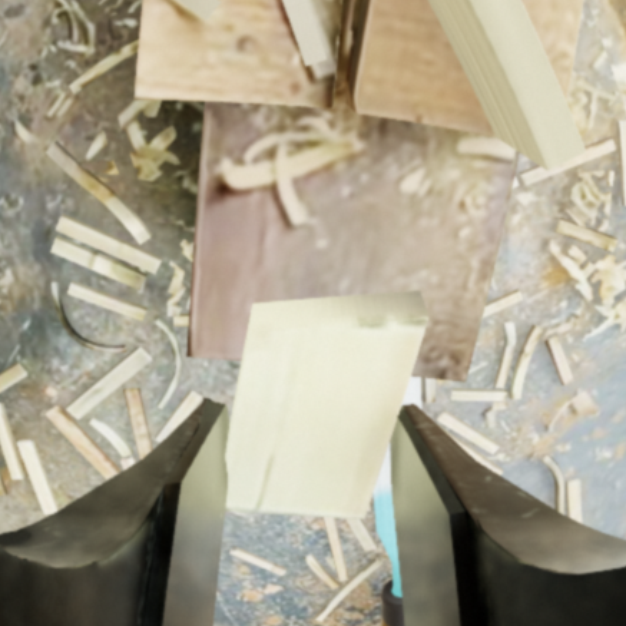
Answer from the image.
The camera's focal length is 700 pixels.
The photo places the offcut at x=305, y=407 at a depth of 139 mm.
Measured across, the offcut at x=305, y=407 comes to 33 mm.
